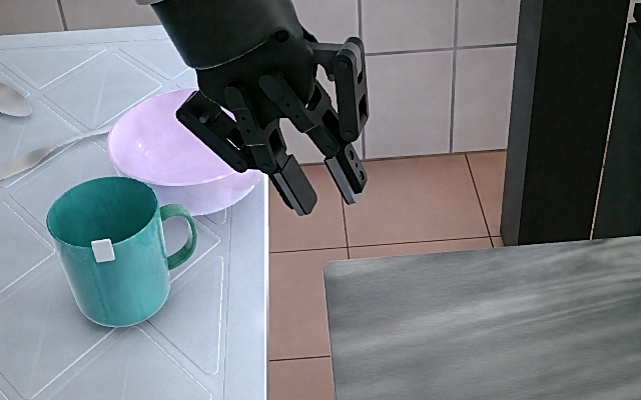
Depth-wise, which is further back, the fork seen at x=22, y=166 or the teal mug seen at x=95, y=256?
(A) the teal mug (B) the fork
(B) the fork
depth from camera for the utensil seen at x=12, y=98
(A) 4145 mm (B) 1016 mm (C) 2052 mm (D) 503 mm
(B) 1016 mm
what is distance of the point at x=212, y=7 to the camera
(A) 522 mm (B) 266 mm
(A) 522 mm
